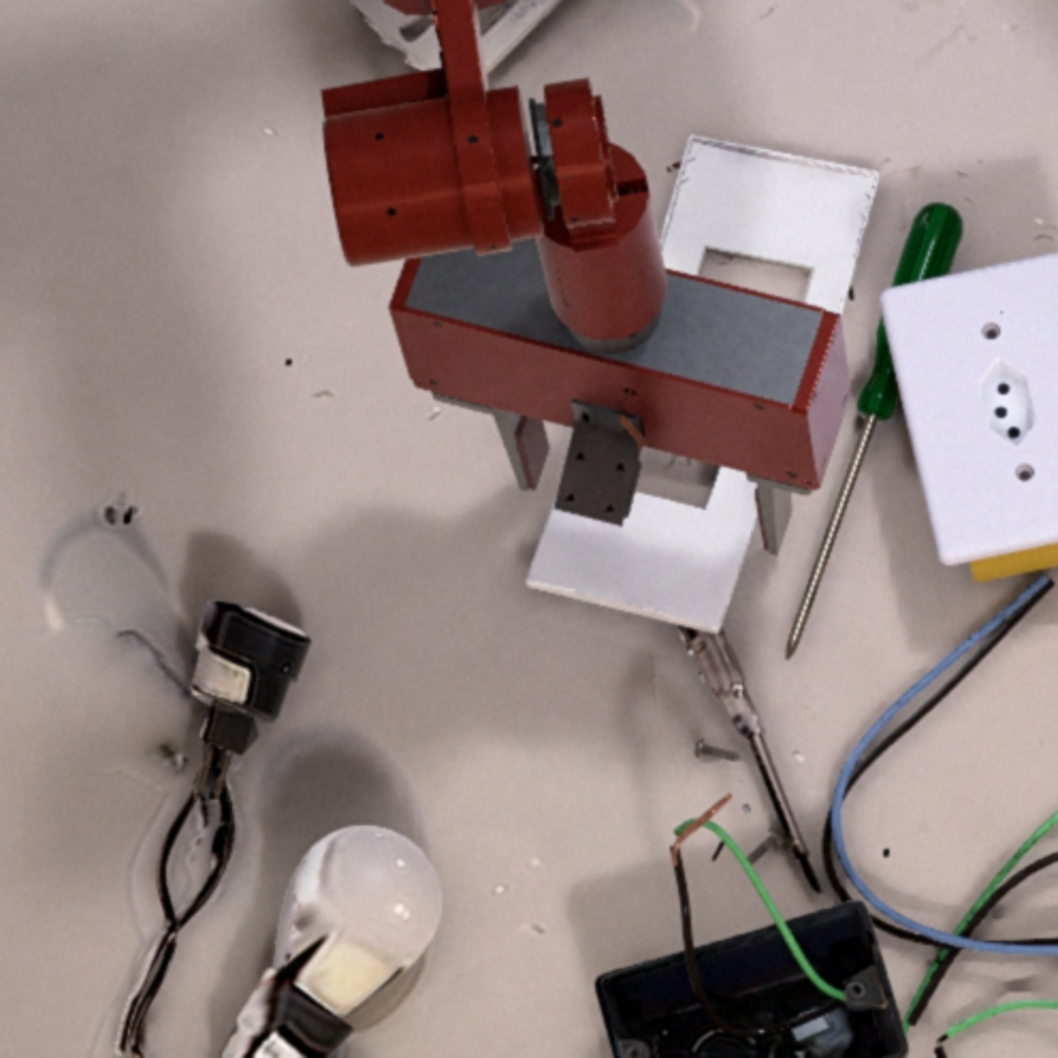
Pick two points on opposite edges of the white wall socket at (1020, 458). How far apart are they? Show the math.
Real size ≈ 12.0 cm
Opposite edges: (977, 268), (1045, 567)
Apparent size = √((1045 − 977)² + (567 − 268)²) = 307 px
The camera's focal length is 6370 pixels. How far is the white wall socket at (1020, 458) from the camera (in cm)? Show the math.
Depth = focal length × real size ÷ apparent size = 6370 × 12.0 ÷ 307 = 249.0 cm
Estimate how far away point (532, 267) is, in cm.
236.3
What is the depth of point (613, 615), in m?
2.523
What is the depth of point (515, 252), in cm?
236.6
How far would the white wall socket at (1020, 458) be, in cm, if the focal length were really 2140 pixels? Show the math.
Depth = focal length × real size ÷ apparent size = 2140 × 12.0 ÷ 307 = 83.6 cm
